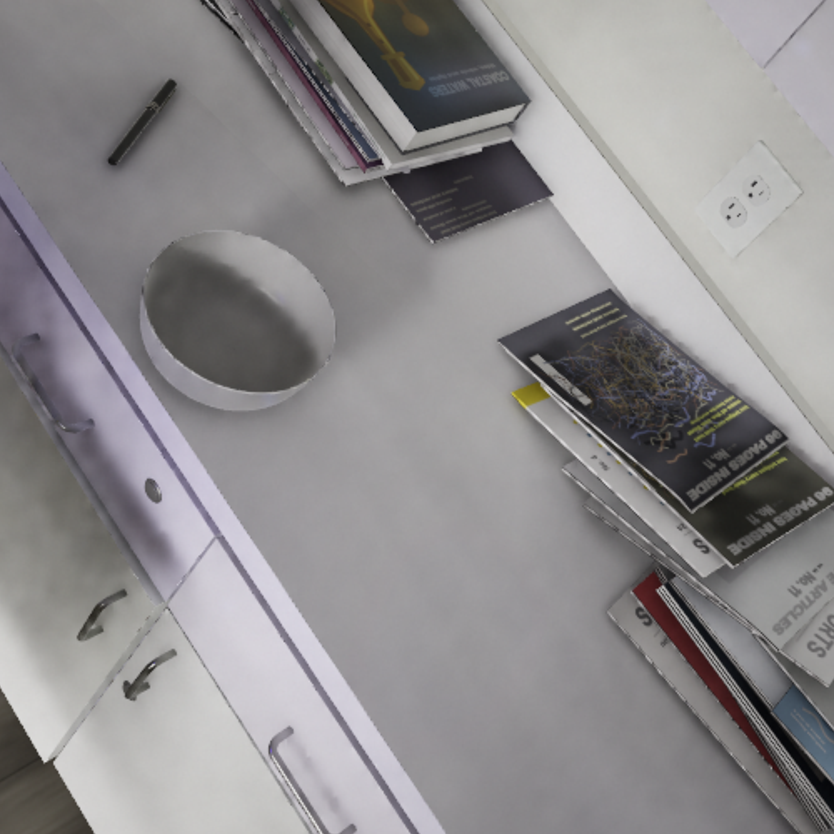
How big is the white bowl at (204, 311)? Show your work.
True span: about 17.4 cm
Edges: (140, 320), (334, 320)
Span in the image = 334 - 140 = 194 px
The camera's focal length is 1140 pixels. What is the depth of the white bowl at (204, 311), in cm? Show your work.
Distance = focal length * true span / span in the image = 1140 * 17.4 / 194 = 102.2 cm
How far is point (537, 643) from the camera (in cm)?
104.5
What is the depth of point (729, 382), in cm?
130.2
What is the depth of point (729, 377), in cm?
129.9
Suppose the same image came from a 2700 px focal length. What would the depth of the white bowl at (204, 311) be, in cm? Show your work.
Distance = focal length * true span / span in the image = 2700 * 17.4 / 194 = 242.2 cm
